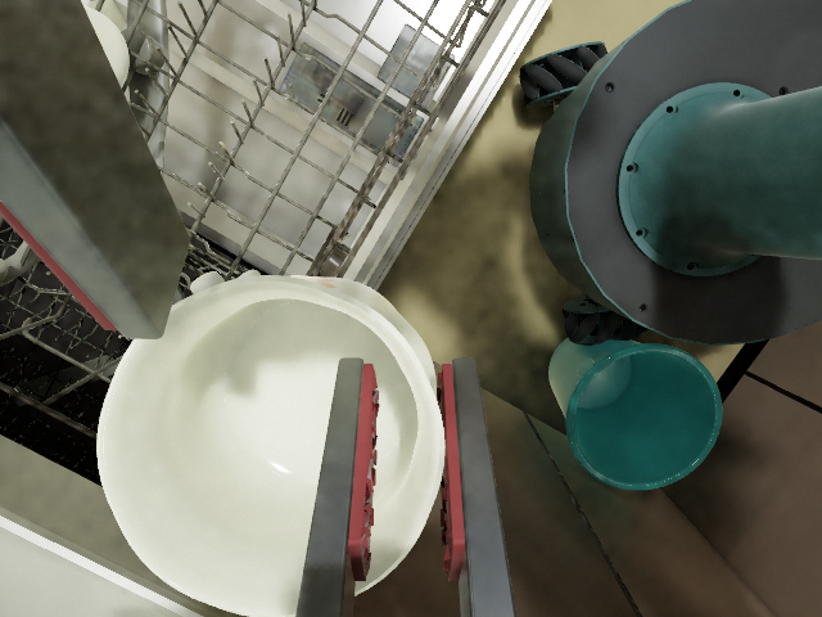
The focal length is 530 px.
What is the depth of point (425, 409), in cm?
10.2
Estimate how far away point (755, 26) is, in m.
0.671
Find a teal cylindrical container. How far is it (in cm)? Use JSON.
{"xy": [626, 429], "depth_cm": 95.1}
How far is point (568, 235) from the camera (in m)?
0.742
